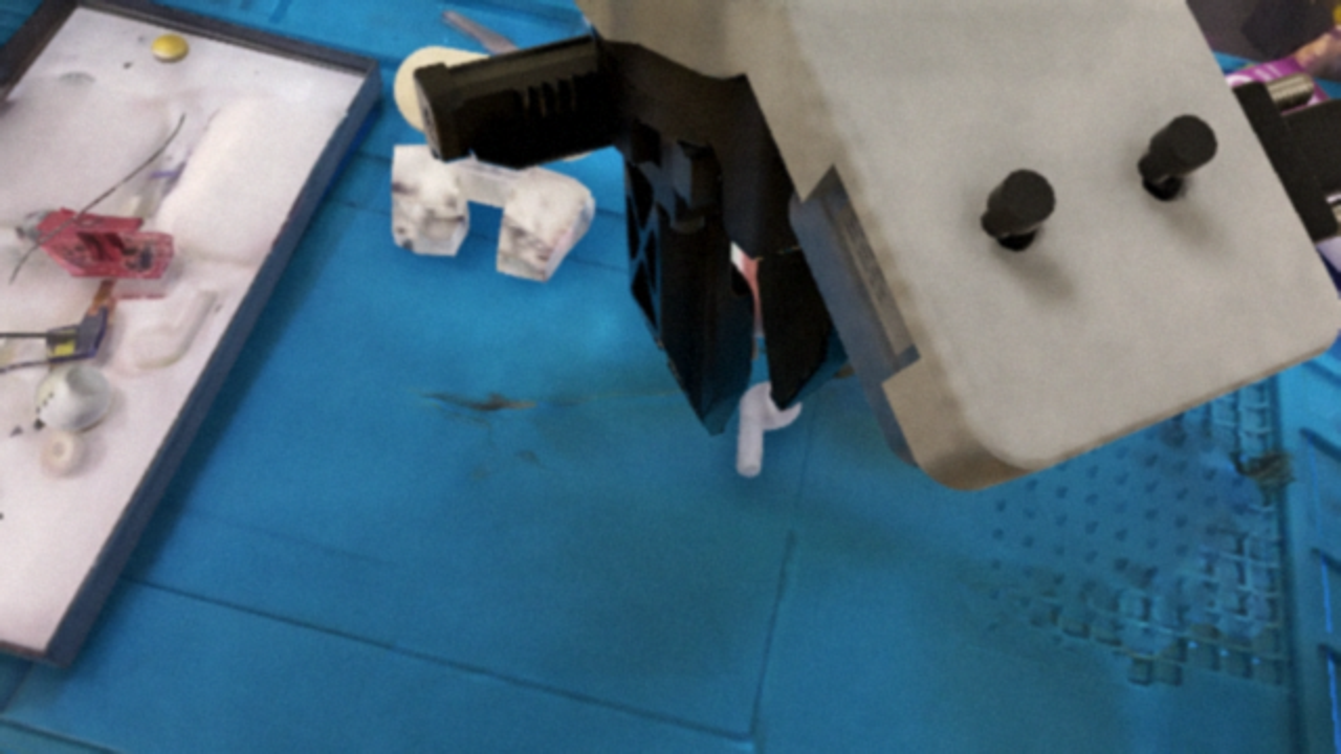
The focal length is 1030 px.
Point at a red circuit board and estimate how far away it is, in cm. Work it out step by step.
Location: (124, 248)
Opposite edges: (75, 211), (155, 278)
Apparent size = √((155 - 75)² + (278 - 211)²) = 104 px
Actual size ≈ 2.5 cm
Depth = focal length · actual size / apparent size = 1030 · 2.5 / 104 = 24.8 cm
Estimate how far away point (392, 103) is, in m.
0.314
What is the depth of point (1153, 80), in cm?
11.7
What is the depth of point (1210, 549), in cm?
26.5
